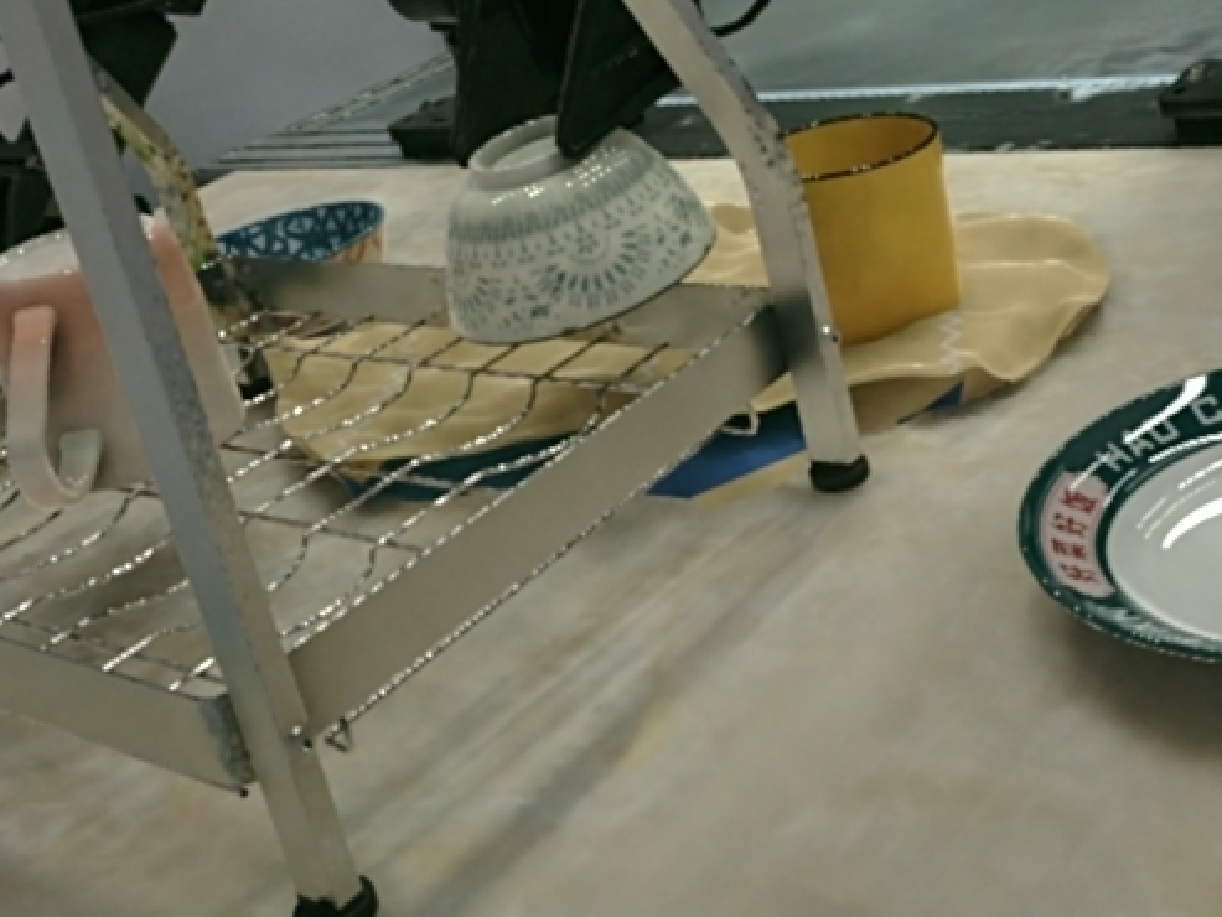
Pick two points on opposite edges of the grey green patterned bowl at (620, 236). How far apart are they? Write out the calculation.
True size ~ 10.3 cm
Edges: (444, 263), (686, 183)
Apparent size = sqrt((686 - 444)**2 + (263 - 183)**2) = 255 px
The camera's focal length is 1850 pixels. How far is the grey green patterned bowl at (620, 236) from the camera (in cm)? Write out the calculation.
Distance from the camera = focal length * true size / apparent size = 1850 * 10.3 / 255 = 74.7 cm
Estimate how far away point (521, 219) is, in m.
0.72
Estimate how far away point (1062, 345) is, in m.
0.80
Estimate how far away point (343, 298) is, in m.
0.89
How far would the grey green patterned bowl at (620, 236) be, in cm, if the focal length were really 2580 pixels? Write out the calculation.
Distance from the camera = focal length * true size / apparent size = 2580 * 10.3 / 255 = 104.2 cm
